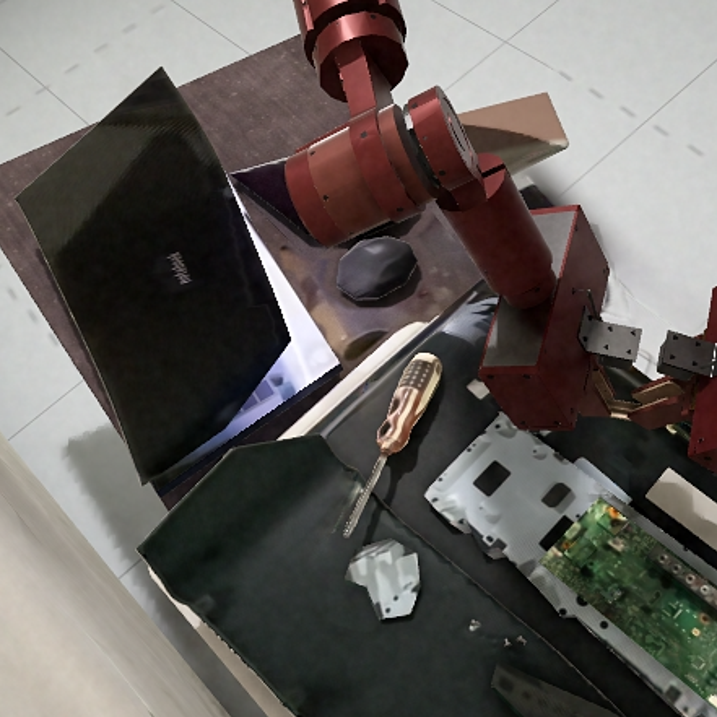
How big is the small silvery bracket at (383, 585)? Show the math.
True span ≈ 6.7 cm
Opposite edges: (377, 541), (388, 619)
Apparent span = √((388 - 377)² + (619 - 541)²) = 79 px
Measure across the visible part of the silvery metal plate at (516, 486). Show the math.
True span ≈ 10.6 cm
Opposite edges: (616, 655), (695, 554)
Apparent span = √((695 - 616)² + (655 - 554)²) = 128 px
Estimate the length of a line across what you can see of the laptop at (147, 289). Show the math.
True span ≈ 24.8 cm
Opposite edges: (78, 330), (255, 227)
Apparent span = √((255 - 78)² + (330 - 227)²) = 205 px
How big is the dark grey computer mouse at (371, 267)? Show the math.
True span ≈ 9.6 cm
Opposite edges: (338, 267), (414, 267)
Apparent span = 414 - 338 = 76 px
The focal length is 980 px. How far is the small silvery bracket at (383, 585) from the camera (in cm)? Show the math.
Distance from the camera = focal length · true span / apparent span = 980 · 6.7 / 79 = 83.1 cm
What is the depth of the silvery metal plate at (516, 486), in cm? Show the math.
Distance from the camera = focal length · true span / apparent span = 980 · 10.6 / 128 = 81.2 cm
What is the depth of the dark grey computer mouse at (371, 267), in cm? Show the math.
Distance from the camera = focal length · true span / apparent span = 980 · 9.6 / 76 = 123.8 cm
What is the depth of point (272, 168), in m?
1.282
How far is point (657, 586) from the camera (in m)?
0.777
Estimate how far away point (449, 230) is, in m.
1.220
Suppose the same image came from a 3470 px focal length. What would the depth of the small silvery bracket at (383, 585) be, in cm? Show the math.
Distance from the camera = focal length · true span / apparent span = 3470 · 6.7 / 79 = 294.3 cm
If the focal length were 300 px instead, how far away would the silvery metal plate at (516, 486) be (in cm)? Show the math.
Distance from the camera = focal length · true span / apparent span = 300 · 10.6 / 128 = 24.8 cm
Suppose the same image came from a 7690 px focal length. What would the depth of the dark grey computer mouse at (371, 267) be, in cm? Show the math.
Distance from the camera = focal length · true span / apparent span = 7690 · 9.6 / 76 = 971.4 cm
